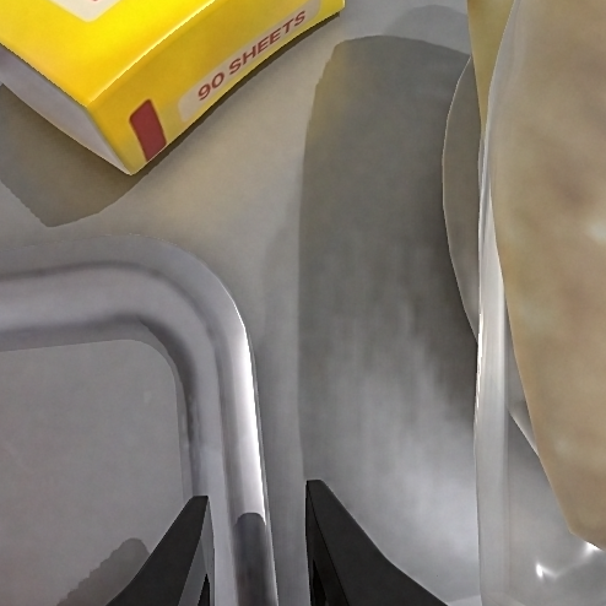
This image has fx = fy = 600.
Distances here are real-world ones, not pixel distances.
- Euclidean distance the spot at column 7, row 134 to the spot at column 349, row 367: 0.145 m.
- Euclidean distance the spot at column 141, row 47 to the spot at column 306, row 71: 0.070 m.
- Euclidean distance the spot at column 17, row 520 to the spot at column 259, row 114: 0.146 m.
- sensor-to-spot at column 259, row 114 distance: 0.192 m.
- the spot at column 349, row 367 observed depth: 0.165 m.
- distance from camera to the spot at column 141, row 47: 0.144 m.
